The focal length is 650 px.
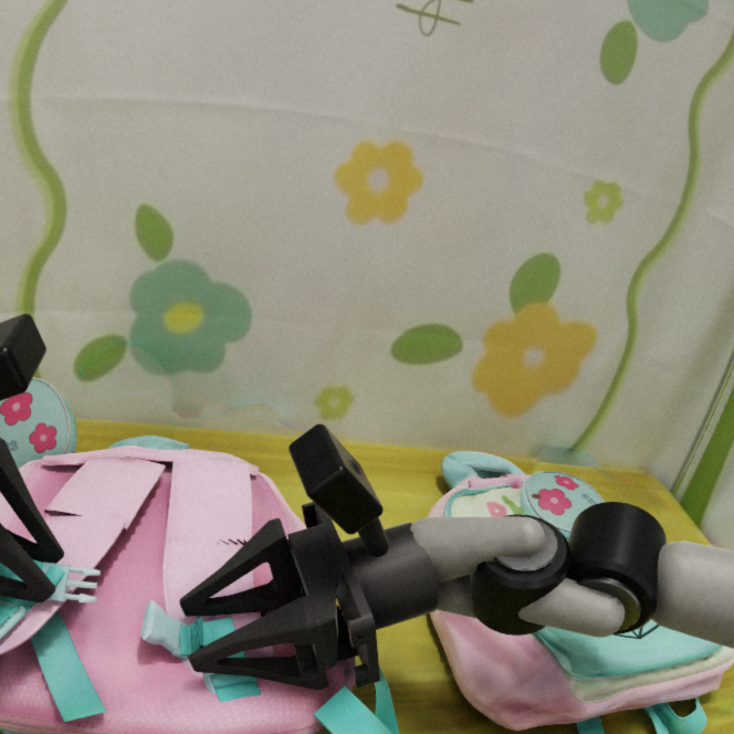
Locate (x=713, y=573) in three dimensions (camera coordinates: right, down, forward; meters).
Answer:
(0.200, 0.106, 0.318)

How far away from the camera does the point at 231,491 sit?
0.481 meters

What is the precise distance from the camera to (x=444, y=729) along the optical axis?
1.317 feet

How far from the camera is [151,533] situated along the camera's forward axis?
44.3cm

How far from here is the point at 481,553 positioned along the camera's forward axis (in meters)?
0.343

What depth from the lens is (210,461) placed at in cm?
52.1

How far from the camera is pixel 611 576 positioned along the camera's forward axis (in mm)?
329

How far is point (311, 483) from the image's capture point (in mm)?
294

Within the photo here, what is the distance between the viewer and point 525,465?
769 mm

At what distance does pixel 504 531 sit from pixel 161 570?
0.741 feet

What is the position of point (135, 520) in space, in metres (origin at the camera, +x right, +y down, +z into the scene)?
(-0.176, 0.114, 0.458)

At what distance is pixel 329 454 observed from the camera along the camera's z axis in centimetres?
30.2

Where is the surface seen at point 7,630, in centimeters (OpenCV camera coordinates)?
(-18.4, 12.9, 27.3)
